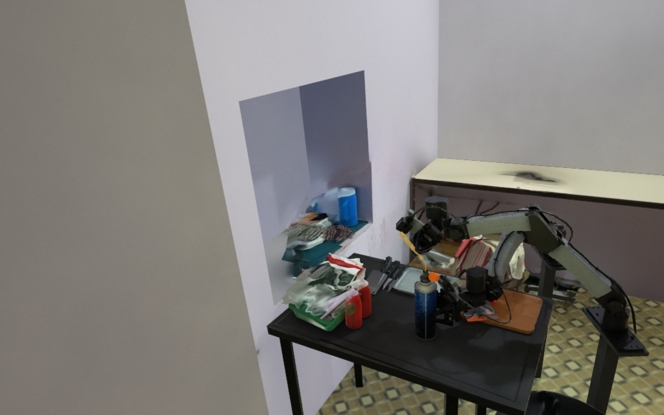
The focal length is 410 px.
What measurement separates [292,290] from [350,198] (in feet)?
2.077

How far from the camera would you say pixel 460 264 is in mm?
1955

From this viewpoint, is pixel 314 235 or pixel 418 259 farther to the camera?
pixel 418 259

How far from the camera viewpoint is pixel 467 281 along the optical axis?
128.1 cm

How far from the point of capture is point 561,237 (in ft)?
4.024

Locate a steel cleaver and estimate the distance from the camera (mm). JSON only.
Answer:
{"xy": [377, 279], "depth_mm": 1621}

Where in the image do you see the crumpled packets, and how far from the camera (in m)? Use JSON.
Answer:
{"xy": [321, 292], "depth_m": 1.424}

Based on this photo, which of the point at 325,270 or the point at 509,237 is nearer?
the point at 509,237

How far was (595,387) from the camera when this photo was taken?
4.410 feet

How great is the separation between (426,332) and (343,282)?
33.8 cm

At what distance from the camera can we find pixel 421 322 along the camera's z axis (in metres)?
1.268

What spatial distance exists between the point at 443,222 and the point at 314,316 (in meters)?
0.528

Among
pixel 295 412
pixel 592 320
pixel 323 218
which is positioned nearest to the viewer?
pixel 592 320

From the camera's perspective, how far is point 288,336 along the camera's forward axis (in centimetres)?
138.0

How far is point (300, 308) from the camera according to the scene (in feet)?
4.688

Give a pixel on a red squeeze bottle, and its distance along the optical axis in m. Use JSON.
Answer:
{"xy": [355, 312], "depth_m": 1.344}

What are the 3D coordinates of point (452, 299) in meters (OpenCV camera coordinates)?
(0.369, 0.284, 1.268)

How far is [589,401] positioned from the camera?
139.1 cm

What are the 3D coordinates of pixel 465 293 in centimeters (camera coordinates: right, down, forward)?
(42.5, 27.3, 131.0)

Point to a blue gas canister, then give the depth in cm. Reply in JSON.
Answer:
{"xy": [426, 303], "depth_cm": 123.5}

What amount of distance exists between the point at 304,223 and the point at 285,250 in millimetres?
232

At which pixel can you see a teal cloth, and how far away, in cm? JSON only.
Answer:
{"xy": [312, 260], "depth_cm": 173.7}
